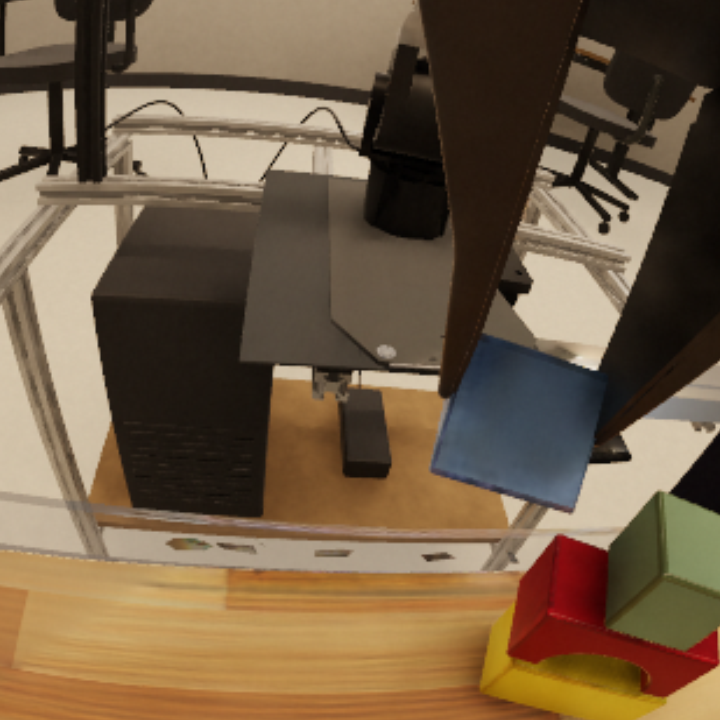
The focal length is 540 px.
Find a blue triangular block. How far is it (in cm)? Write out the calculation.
Position in the image: (539, 425)
Opposite edges: (498, 493), (540, 351)
Size in pixels = √((540 − 498)² + (493 − 351)²) = 148 px
Actual size ≈ 2.8 cm
Depth = focal length × actual size ÷ size in pixels = 540 × 2.8 ÷ 148 = 10.2 cm
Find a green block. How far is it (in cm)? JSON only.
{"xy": [679, 567], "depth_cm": 11.4}
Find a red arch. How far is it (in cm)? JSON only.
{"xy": [551, 593], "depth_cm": 13.8}
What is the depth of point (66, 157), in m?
1.455
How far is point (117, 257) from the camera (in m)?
0.431
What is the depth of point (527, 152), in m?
0.053
